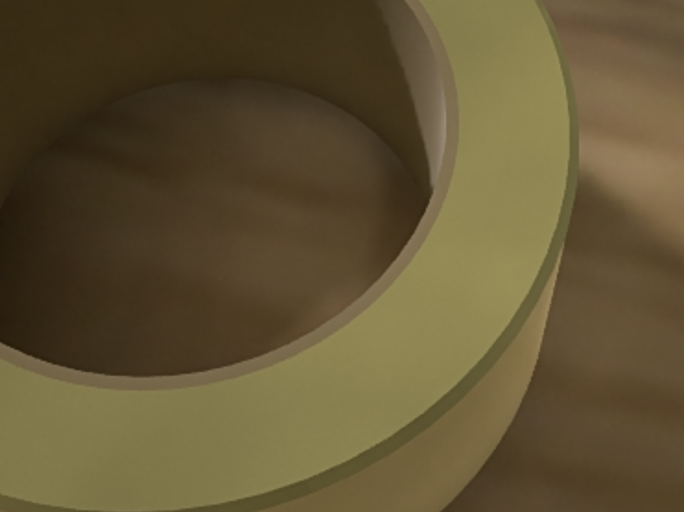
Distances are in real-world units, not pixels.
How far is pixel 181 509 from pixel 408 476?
1.28 inches

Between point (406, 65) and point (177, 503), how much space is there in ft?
0.26

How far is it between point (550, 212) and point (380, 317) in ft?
0.09

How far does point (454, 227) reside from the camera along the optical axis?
0.601 ft

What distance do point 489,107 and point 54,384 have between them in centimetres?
6.9

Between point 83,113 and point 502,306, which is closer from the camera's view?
point 502,306

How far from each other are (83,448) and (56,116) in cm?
8.8

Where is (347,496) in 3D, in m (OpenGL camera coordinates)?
(0.001, -0.030, -0.177)

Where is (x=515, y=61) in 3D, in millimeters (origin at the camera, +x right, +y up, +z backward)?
(25, 28, -195)

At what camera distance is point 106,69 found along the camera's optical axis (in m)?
0.24

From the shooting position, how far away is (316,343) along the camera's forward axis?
176 mm

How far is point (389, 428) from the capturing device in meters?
0.17

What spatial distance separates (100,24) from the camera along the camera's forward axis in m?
0.23

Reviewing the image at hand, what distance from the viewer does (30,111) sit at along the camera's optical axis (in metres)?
0.24

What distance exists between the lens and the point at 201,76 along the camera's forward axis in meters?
0.25

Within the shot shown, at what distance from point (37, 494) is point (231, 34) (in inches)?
3.88

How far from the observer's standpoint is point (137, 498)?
168 millimetres

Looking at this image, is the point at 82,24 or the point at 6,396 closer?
the point at 6,396

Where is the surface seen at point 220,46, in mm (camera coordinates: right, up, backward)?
(-21, 37, -244)

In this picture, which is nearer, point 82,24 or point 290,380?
point 290,380

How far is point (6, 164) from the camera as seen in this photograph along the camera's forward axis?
23.8 cm
